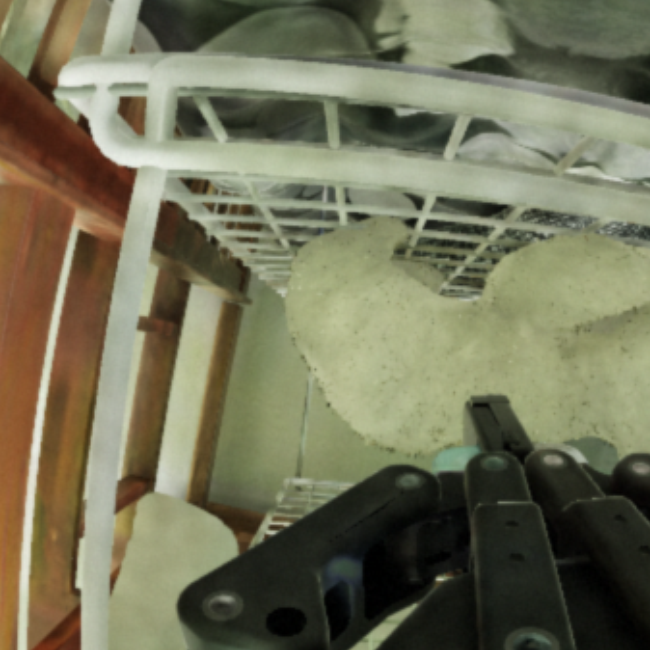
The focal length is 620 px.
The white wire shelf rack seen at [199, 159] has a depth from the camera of 11.4 cm.
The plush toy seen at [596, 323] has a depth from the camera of 23.9 cm.
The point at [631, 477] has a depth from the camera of 11.1 cm.
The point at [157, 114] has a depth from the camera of 11.0 cm.
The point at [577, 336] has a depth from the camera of 21.9 cm.
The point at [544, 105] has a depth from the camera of 10.1 cm.
